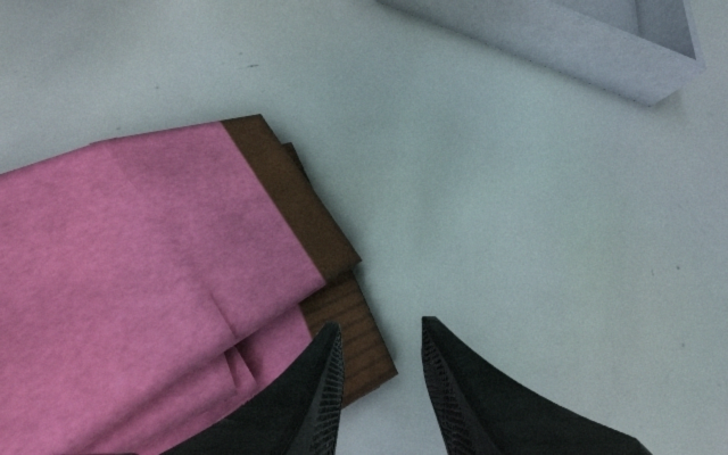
In the wrist cam, what up/down offset separates the end effector's pointing axis from the surface at (659, 15)?

up: 20.2 cm

sideways + vertical offset from gripper axis to the surface at (94, 39)

left: 18.2 cm, up: 14.4 cm

Measure the sideways offset of the surface at (26, 182) from the jaws.

left: 14.8 cm

How much left-right adjustment before the fingers are lined up with the surface at (659, 15)?

right: 26.7 cm

If we only count the gripper's forward direction, how far is the surface at (659, 15) from the fingertips?

21.4 cm

Work out how far the surface at (94, 39) is from the camera's viewpoint.

17.9 cm

